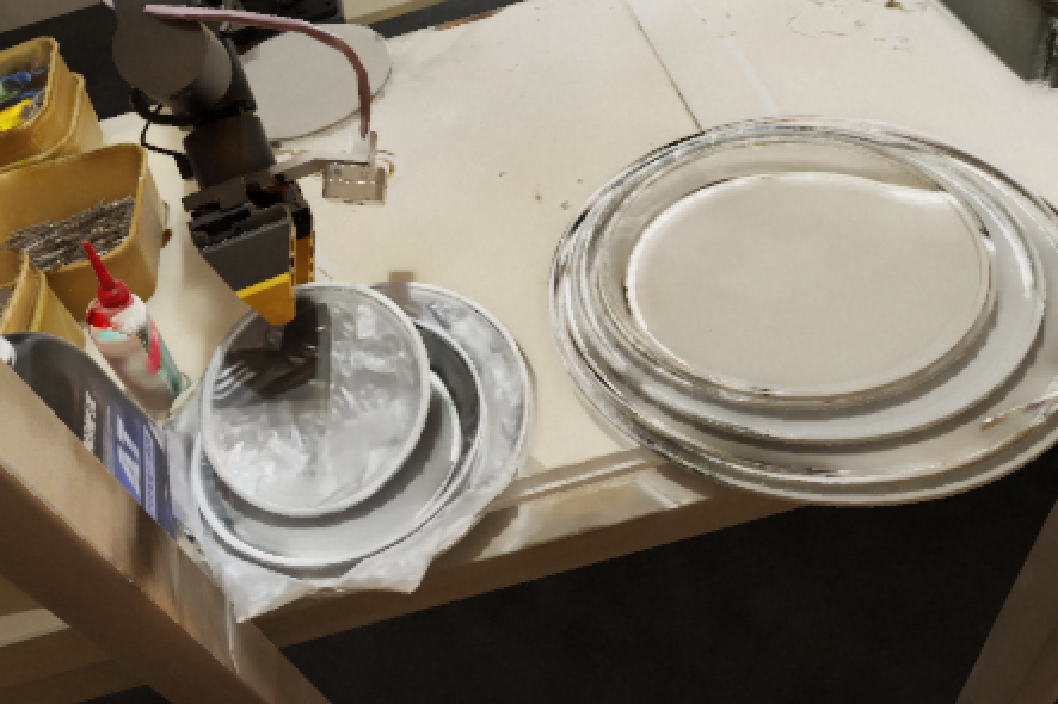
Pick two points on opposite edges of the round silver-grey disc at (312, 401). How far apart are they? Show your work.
Real size ≈ 16.6 cm
Endpoints: (228, 486), (403, 311)
Size in the image = √((403 − 228)² + (486 − 311)²) = 247 px
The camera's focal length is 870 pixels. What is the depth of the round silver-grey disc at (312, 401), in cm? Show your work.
Distance = focal length × real size ÷ size in the image = 870 × 16.6 ÷ 247 = 58.5 cm
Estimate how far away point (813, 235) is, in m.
0.638
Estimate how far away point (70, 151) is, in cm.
86.5
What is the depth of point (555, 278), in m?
0.681
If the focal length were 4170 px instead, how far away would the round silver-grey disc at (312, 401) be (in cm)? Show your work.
Distance = focal length × real size ÷ size in the image = 4170 × 16.6 ÷ 247 = 280.3 cm
